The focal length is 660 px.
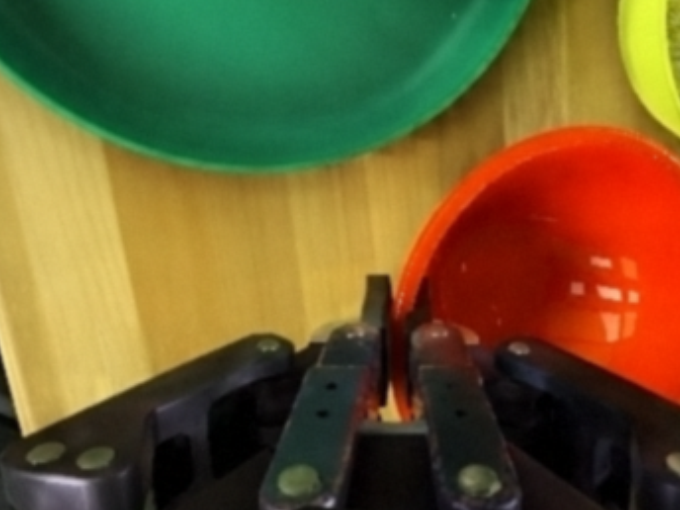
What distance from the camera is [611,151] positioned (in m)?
0.184

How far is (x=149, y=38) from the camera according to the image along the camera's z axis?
20.1 cm

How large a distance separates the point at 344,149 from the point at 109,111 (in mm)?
69

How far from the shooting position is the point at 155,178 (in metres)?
0.216

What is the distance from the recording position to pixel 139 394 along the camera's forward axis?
132mm

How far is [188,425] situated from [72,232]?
106 millimetres

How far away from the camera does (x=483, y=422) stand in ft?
0.362

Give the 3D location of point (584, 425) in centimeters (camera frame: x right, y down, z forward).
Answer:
(4.8, 3.3, 12.7)

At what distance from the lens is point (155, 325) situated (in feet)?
0.753

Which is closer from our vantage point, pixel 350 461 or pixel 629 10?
pixel 350 461

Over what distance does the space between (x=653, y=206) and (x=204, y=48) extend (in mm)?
149

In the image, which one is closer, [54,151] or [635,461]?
[635,461]

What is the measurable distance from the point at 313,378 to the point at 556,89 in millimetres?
161

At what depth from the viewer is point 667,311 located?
0.214 meters

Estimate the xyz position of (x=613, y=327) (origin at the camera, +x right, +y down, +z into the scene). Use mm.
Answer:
(96, 25, 226)

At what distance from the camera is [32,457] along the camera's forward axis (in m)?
0.115

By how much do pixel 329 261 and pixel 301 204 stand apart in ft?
0.075

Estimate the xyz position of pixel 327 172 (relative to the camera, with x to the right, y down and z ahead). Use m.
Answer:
(-0.004, -0.028, 0.226)

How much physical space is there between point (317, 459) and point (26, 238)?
14.8cm

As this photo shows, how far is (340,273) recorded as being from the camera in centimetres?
23.8
